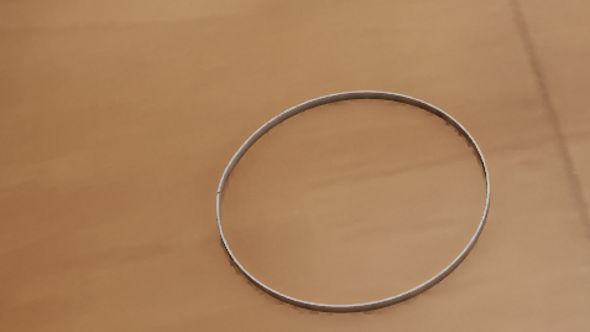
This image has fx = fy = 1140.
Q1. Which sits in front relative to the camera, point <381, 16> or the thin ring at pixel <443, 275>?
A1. The thin ring at pixel <443, 275>

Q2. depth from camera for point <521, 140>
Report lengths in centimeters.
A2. Roughly 34.1 cm

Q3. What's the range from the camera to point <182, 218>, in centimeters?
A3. Roughly 34.3 cm

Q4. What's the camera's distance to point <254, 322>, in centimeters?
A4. Roughly 31.5 cm

